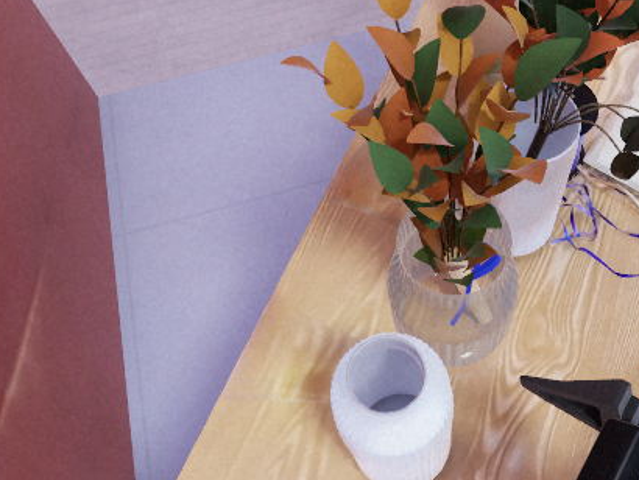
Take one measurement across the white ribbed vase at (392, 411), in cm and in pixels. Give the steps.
Real size ≈ 9.2 cm
Opposite edges: (332, 411), (453, 411)
Size in the image = 453 - 332 = 121 px
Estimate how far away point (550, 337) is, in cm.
77.4
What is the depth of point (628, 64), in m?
0.949
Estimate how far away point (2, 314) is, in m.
1.076
